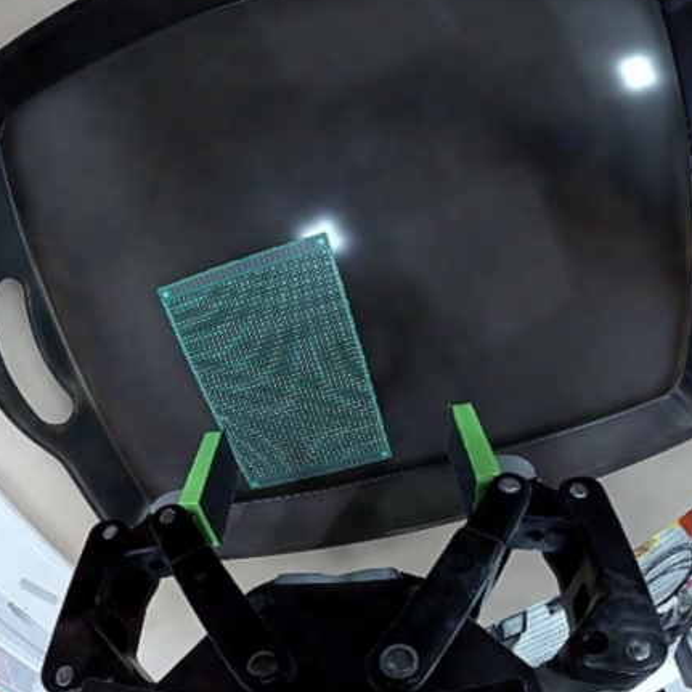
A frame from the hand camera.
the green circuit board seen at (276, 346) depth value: 19 cm
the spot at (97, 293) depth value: 17 cm
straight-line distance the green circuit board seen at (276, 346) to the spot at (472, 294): 9 cm
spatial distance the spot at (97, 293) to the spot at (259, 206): 9 cm
